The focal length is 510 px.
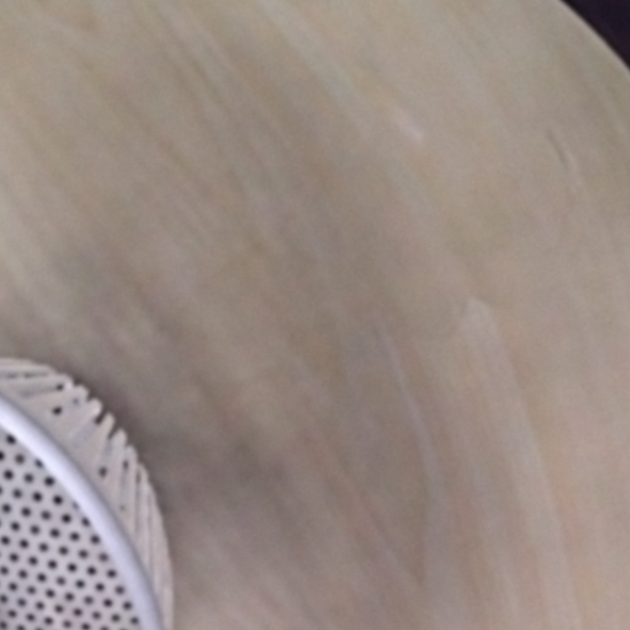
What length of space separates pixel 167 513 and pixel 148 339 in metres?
0.058

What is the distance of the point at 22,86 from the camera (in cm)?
14.0

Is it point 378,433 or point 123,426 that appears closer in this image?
point 123,426

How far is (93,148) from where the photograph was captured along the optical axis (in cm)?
14.7

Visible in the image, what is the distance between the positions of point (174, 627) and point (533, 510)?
154 millimetres

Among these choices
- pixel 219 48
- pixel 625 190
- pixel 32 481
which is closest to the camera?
pixel 32 481

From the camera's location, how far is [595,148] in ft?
0.673

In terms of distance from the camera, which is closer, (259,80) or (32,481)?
(32,481)

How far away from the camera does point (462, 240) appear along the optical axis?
0.182 meters

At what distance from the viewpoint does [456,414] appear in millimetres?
182

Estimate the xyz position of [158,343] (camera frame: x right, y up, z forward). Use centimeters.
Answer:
(-4.8, -0.8, 15.2)

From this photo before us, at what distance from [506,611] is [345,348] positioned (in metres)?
0.143

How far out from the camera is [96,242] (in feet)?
0.481

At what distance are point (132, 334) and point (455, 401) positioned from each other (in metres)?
0.114

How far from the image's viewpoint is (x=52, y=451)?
0.058 meters

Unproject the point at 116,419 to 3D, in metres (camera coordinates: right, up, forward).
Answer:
(-0.062, -0.032, 0.147)

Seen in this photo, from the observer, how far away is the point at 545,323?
0.194 m

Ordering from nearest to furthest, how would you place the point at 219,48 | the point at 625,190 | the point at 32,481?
1. the point at 32,481
2. the point at 219,48
3. the point at 625,190

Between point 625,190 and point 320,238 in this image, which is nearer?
point 320,238

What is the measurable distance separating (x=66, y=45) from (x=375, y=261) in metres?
0.126

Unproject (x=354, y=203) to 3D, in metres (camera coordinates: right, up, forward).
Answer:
(0.014, 0.038, 0.170)

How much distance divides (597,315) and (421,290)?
0.090 m

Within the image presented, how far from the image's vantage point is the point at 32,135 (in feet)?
0.463
